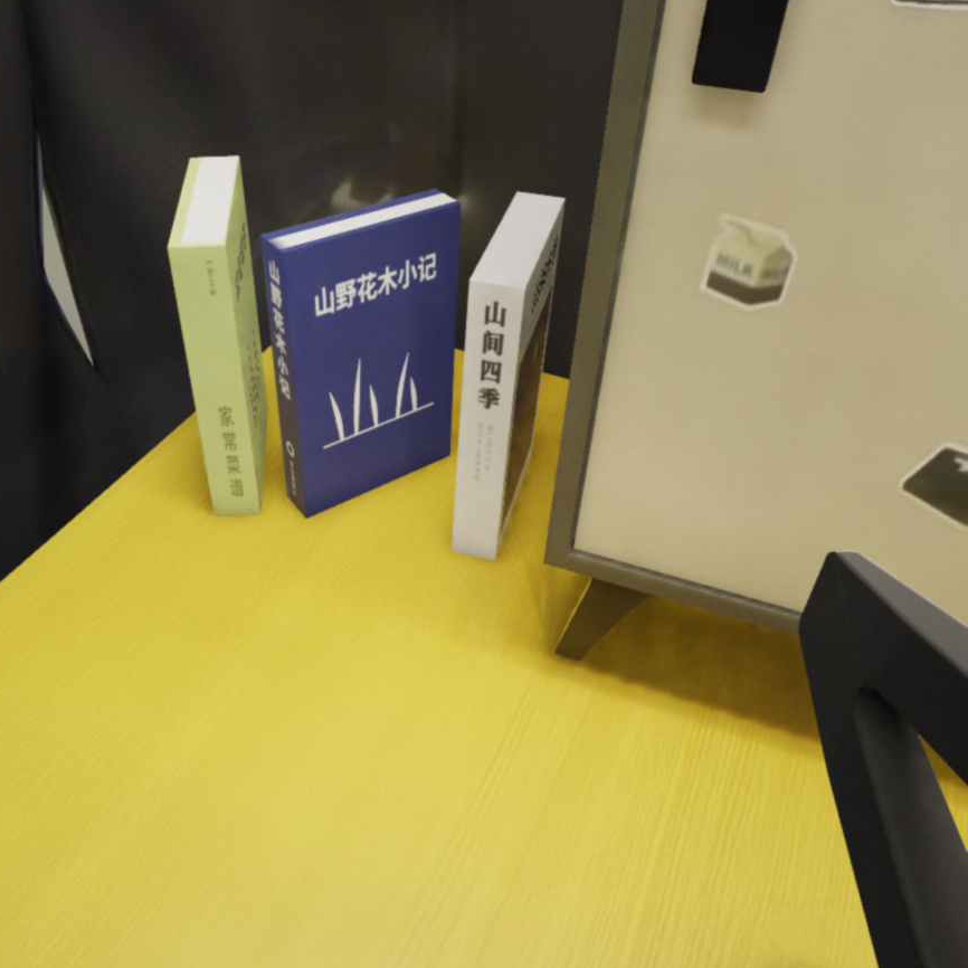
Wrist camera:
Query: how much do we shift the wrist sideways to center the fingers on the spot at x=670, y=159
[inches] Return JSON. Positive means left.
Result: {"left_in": -5.1}
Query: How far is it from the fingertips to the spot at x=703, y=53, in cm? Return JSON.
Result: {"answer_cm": 34.3}
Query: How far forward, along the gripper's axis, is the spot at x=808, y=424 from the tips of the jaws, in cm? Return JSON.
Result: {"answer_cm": 31.5}
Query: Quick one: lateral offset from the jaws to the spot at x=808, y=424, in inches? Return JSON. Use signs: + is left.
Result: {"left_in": -8.6}
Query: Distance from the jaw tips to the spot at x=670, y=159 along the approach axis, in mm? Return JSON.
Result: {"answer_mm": 352}
